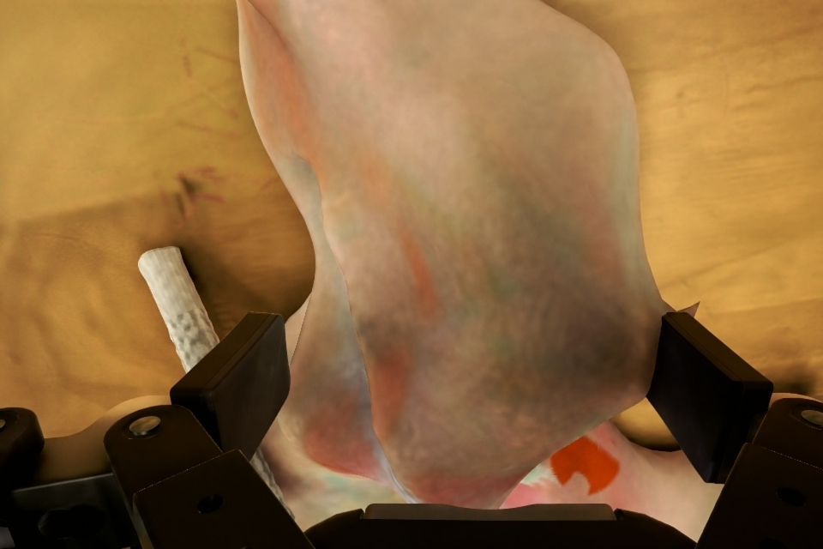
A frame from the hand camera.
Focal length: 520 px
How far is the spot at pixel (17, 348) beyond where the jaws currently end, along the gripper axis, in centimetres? Approx. 5.2cm.
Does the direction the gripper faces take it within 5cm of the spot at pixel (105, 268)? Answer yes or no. no
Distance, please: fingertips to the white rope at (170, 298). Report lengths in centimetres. Around 10.0cm to the white rope at (170, 298).
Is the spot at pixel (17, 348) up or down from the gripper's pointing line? To aim directly at the spot at pixel (17, 348), the end effector must shift, in its own frame, down.
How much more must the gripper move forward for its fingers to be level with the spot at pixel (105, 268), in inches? 2.0in or so.
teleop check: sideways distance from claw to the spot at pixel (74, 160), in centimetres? 12.7cm to the left to line up with the spot at pixel (74, 160).
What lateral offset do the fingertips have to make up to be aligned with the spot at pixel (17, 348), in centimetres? Looks like 16.5cm to the left.
